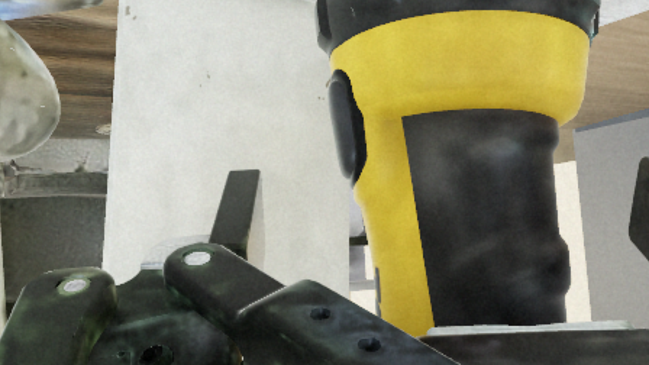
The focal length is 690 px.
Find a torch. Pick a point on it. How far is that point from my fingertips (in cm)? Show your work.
Where the fingertips would meet: at (438, 178), depth ≈ 17.2 cm
Torch: at (433, 60), depth ≈ 14.0 cm
Ahead = object depth - fingertip depth = 14.0 - 17.2 = -3.2 cm
Right of the fingertips ≈ -0.6 cm
Down from the fingertips ≈ -2.4 cm
Straight-line distance = √(ahead² + right² + down²) = √((-3.2)² + (-0.6)² + (-2.4)²) = 4.0 cm
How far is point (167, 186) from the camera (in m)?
0.204
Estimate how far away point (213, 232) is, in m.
0.127
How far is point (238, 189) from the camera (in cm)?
14.4
